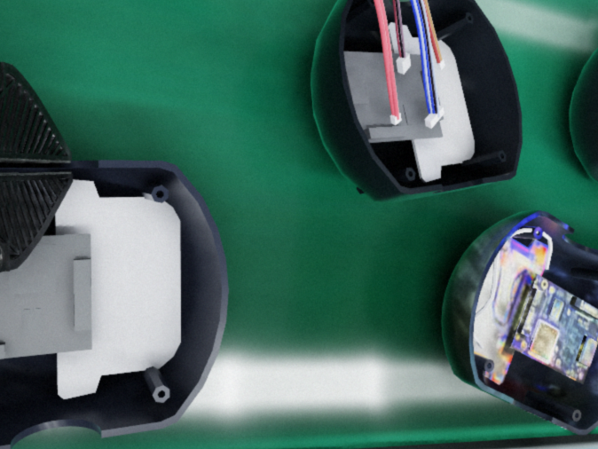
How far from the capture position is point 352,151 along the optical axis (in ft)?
0.75

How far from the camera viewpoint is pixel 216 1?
0.856 feet

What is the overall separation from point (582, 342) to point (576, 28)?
0.594 feet

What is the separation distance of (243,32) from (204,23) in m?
0.02

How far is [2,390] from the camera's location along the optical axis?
0.687 feet

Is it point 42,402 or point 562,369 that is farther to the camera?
point 562,369

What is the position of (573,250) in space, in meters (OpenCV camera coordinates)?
(0.145, 0.013, 0.322)

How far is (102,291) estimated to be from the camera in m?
0.21

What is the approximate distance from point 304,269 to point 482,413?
0.14 meters

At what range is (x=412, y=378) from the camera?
316 millimetres

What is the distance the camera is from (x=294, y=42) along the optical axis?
10.95 inches

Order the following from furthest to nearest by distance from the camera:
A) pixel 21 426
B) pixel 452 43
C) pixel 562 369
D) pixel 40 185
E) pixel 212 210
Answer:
pixel 562 369 → pixel 452 43 → pixel 212 210 → pixel 21 426 → pixel 40 185

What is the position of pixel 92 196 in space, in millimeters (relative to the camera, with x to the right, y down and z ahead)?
(-72, -10, 203)

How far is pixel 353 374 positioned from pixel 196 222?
0.14 metres

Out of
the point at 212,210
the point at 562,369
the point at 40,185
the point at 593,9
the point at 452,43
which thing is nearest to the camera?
the point at 40,185

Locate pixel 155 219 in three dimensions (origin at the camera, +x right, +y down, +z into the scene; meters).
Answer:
(-0.052, -0.002, 0.212)

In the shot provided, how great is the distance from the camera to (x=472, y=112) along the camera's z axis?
0.980ft

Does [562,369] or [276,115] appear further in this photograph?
[562,369]

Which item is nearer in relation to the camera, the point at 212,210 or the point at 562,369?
the point at 212,210

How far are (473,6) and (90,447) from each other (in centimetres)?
26.1

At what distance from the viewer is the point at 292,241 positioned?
0.930 ft

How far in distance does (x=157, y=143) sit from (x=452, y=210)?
6.35 inches

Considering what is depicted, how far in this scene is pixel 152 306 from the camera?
21.5 cm
